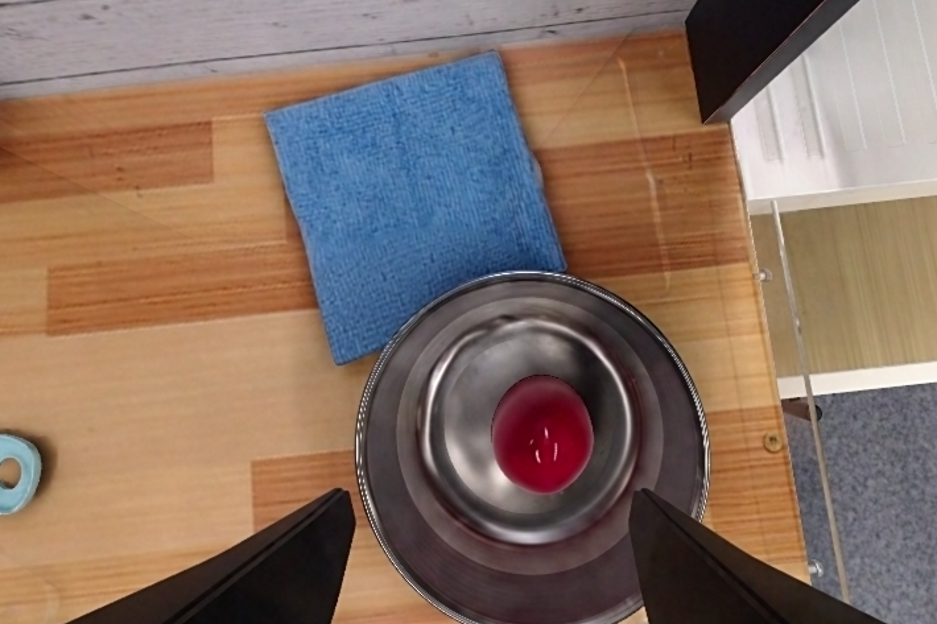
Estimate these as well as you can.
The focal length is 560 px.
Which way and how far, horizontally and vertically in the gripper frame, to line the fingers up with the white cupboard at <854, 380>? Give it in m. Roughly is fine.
Right 0.22 meters, down 0.15 meters.

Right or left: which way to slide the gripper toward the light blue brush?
Left.

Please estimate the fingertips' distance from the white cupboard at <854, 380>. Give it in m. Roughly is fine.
0.32 meters.

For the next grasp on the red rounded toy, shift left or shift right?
Right.

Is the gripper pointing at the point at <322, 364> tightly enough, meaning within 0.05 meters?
No.

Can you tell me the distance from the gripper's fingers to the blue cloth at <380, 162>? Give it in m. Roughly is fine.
0.16 meters.

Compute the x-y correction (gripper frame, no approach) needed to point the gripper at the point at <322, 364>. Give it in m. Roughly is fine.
Left 0.07 meters, down 0.06 meters.

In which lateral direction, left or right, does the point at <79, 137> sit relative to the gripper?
Left.

